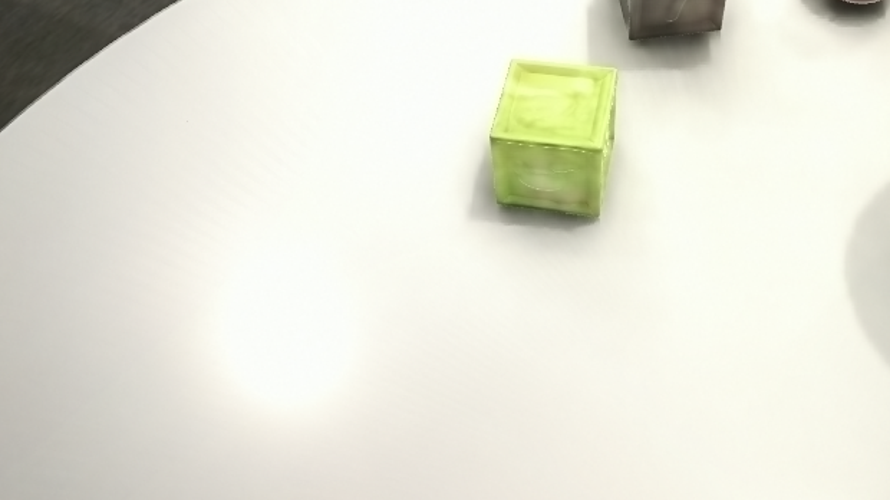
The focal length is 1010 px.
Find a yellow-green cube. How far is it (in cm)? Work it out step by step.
Position in the image: (544, 101)
Endpoints: (542, 209), (561, 63)
Apparent span = √((561 - 542)² + (209 - 63)²) = 147 px
Real span ≈ 7.4 cm
Depth = focal length × real span / apparent span = 1010 × 7.4 / 147 = 50.8 cm
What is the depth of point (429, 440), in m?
0.448
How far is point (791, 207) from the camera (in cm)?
50.6
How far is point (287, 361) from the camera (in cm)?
47.9
